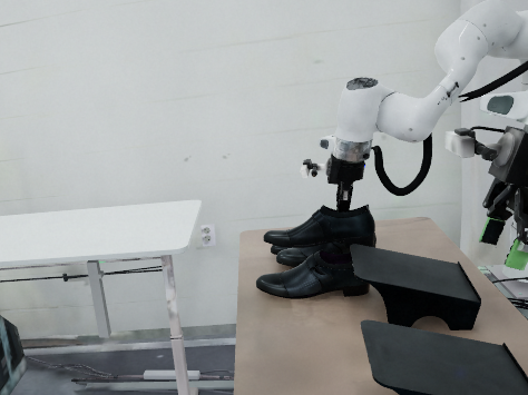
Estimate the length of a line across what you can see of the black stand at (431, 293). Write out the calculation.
Real size ≈ 22.1 cm
Edges: (368, 283), (480, 302)
Size in the image = √((480 - 368)² + (302 - 283)²) = 114 px
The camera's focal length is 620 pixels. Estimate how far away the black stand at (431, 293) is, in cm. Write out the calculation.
Distance from the camera = focal length × real size / size in the image = 620 × 22.1 / 114 = 120.2 cm
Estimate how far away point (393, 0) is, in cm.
265.9
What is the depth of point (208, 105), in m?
2.877
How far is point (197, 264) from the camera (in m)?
3.166
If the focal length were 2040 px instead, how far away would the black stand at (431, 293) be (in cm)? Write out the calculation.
Distance from the camera = focal length × real size / size in the image = 2040 × 22.1 / 114 = 395.5 cm
